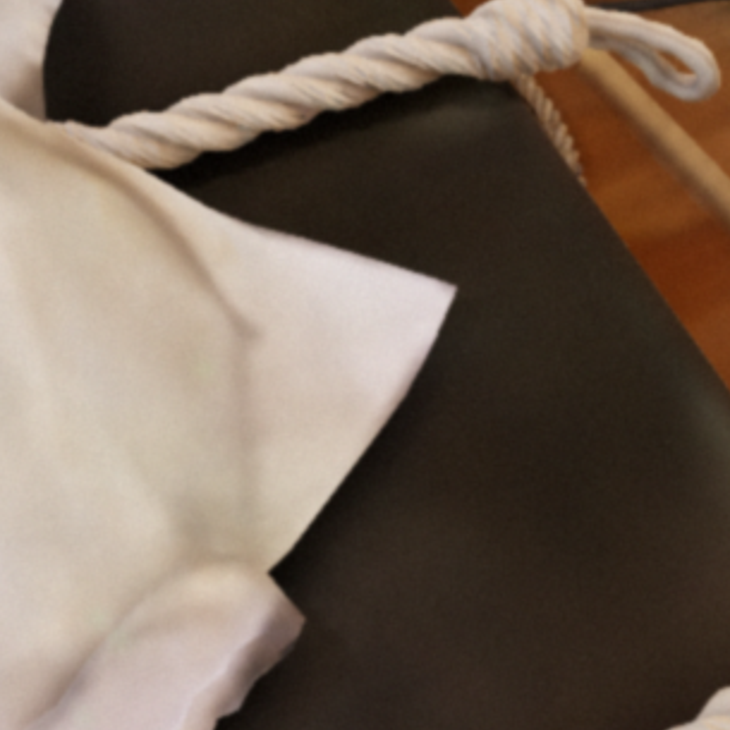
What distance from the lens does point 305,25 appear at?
1.077 feet

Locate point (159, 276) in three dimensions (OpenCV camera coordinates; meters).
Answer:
(-0.033, -0.014, 0.267)

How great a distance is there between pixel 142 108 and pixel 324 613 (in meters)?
0.12

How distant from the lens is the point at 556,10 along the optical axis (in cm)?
30.1

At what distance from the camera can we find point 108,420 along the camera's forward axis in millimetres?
252

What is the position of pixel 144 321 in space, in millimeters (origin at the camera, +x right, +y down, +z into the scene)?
(-35, -7, 262)

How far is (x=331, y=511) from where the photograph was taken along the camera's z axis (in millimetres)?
260

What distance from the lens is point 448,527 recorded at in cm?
25.6

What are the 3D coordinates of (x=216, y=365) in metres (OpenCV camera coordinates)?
(-0.024, 0.000, 0.266)

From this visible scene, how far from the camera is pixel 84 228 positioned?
10.35 inches

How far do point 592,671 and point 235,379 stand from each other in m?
0.07

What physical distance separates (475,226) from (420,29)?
0.135ft

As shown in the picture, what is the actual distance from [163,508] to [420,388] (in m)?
0.05

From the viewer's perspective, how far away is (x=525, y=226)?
11.43 inches

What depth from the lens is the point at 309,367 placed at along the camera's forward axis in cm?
26.9

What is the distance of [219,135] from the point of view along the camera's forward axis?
0.979ft
